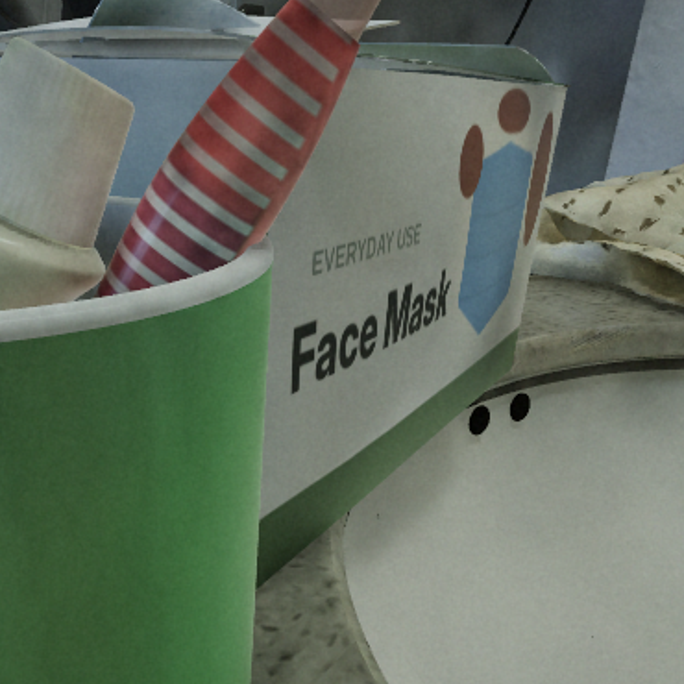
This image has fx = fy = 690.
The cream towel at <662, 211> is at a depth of 48.6 cm.
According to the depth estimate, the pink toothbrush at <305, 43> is 7.6 cm from the camera.
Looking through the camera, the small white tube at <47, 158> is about 8.0 cm away.
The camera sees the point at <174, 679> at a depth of 7.5 cm.
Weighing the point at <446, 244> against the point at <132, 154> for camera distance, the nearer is the point at <132, 154>.
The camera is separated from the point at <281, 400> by 14.5 cm.
